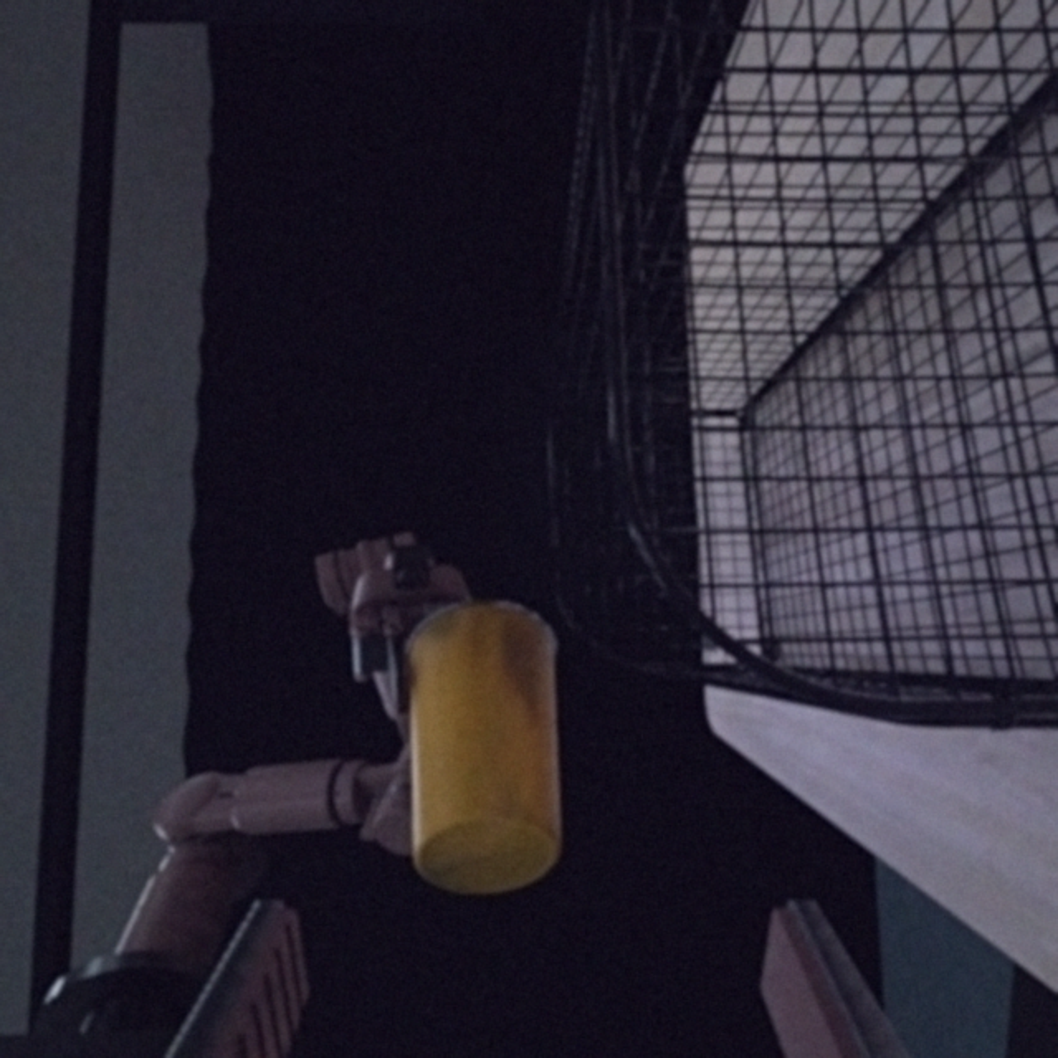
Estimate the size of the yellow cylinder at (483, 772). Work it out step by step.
True size ≈ 13.2 cm
Edges: (480, 600), (486, 892)
Apparent size = √((486 − 480)² + (892 − 600)²) = 292 px
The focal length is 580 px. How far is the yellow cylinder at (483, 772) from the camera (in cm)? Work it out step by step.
Distance from the camera = focal length × true size ÷ apparent size = 580 × 13.2 ÷ 292 = 26.2 cm
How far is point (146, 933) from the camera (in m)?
0.577
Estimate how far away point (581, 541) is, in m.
1.432
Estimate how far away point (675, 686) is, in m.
1.412
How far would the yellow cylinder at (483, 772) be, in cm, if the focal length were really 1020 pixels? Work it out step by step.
Distance from the camera = focal length × true size ÷ apparent size = 1020 × 13.2 ÷ 292 = 46.1 cm
